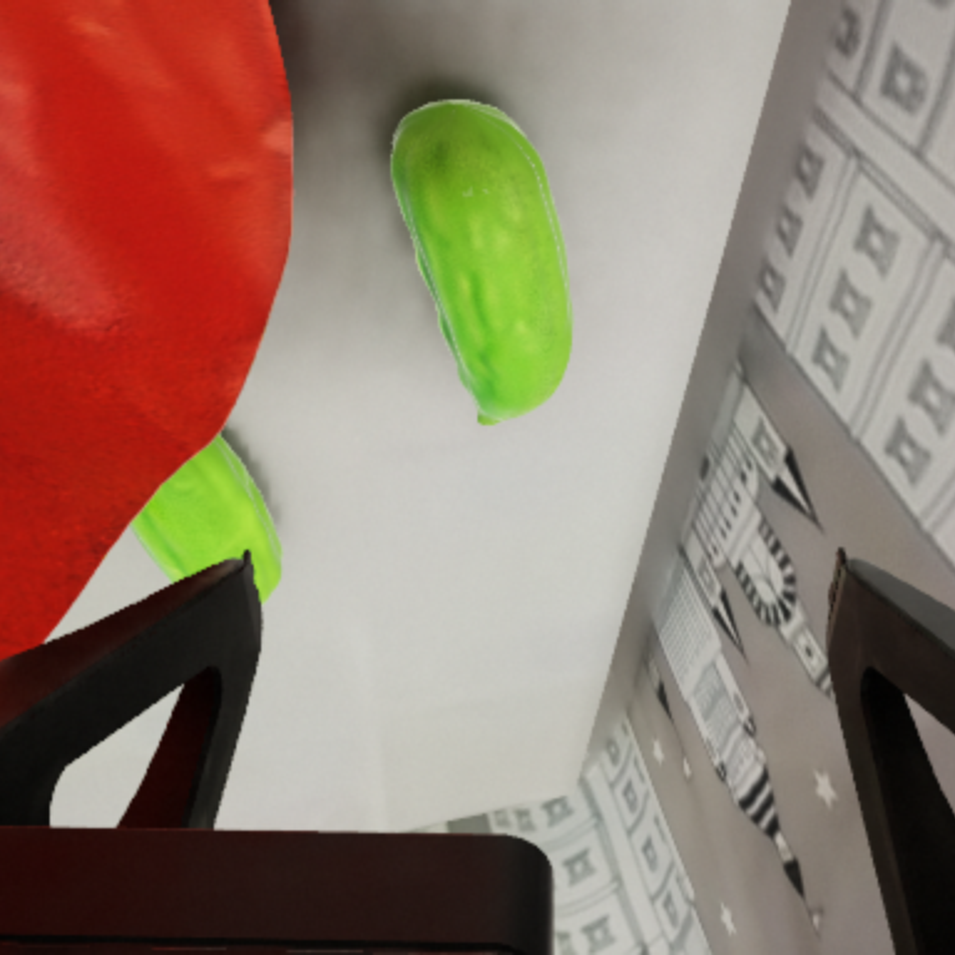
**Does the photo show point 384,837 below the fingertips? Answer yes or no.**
Yes.

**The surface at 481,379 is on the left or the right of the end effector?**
left

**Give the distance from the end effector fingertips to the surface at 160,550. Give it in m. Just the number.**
0.238

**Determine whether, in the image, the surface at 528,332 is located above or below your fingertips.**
Above.

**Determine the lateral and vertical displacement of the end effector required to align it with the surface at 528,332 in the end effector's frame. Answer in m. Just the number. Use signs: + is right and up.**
(-0.006, -0.024)

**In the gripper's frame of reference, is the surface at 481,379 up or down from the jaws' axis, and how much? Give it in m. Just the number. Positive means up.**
-0.046

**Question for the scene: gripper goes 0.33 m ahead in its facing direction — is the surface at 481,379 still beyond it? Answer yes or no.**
No.

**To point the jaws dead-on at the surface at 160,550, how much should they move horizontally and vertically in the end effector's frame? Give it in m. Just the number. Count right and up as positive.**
(-0.138, -0.104)

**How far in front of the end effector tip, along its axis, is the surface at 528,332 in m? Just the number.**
0.169

